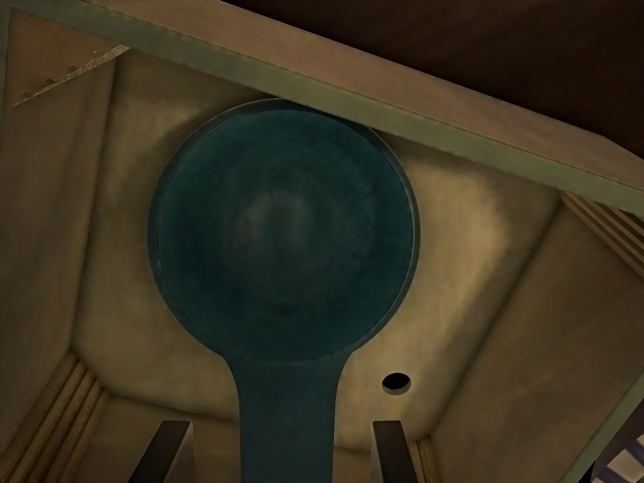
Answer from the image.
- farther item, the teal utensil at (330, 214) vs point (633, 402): teal utensil at (330, 214)
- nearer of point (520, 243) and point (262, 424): point (262, 424)
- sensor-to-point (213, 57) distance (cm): 8.2
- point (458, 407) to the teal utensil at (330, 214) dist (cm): 8.0
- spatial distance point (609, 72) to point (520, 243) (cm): 5.1
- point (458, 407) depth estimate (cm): 17.9
